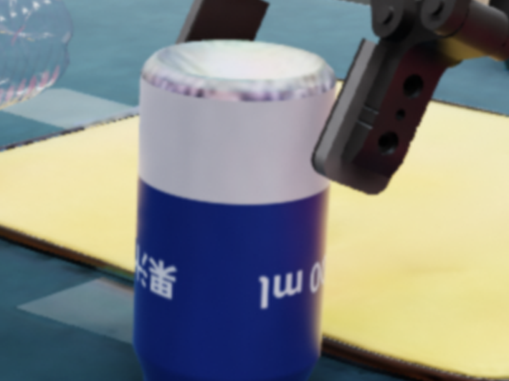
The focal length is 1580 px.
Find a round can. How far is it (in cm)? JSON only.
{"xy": [238, 185], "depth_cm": 43.1}
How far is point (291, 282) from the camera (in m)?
0.44
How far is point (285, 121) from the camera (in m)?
0.43
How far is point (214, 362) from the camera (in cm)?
44.4
